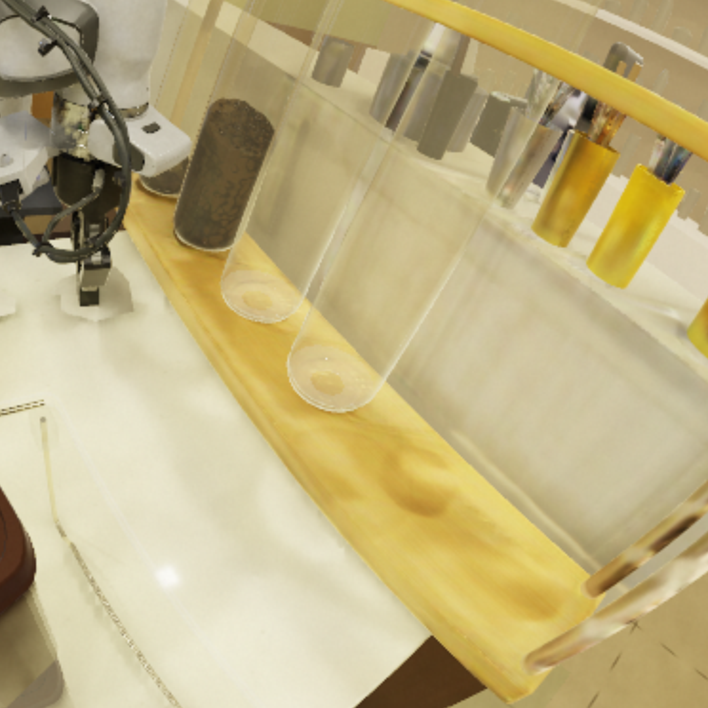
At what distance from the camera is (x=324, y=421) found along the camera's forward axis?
0.504m

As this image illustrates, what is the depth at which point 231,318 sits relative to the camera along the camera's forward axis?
56.5 cm

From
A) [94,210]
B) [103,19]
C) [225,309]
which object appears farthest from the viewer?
[225,309]

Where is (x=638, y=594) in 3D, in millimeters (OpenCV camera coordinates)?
(172, 163, 287)

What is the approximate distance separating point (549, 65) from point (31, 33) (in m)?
0.341

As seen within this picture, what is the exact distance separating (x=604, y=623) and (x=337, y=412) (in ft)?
1.006

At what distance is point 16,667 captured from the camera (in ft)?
0.502

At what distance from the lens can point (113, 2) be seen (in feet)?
0.999

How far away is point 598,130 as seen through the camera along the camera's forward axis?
0.431 m

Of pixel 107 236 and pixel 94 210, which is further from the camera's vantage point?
pixel 94 210

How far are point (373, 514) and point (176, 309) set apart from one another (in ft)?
1.032

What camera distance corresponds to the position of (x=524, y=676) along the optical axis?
0.356m

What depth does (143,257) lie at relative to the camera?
0.627 meters

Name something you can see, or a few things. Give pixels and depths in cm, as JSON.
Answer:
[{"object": "empty glass tube jar", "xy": [354, 52], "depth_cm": 38.2}, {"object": "wooden jar rack", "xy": [472, 560], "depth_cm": 43.4}]

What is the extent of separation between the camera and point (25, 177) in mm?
340

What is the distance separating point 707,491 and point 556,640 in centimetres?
15.3

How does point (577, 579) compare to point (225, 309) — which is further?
point (225, 309)

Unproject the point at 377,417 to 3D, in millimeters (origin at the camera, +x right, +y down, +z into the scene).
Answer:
(23, 64, 532)
